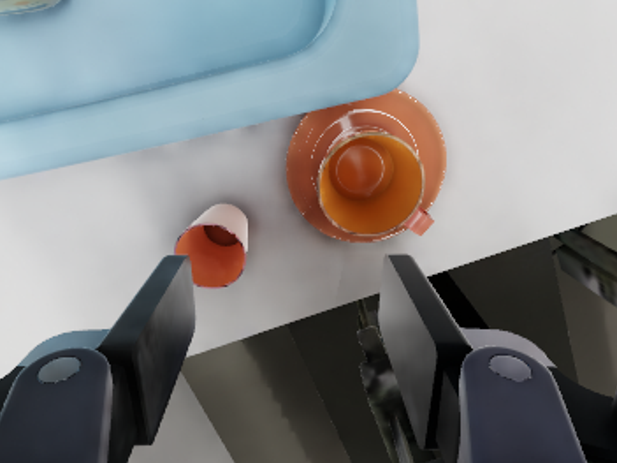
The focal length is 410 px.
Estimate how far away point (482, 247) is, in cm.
28.2
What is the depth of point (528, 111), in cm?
25.2
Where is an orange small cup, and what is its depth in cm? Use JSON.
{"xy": [224, 261], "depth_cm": 26.3}
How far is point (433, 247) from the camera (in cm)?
28.3
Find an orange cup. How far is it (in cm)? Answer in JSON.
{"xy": [371, 191], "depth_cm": 26.3}
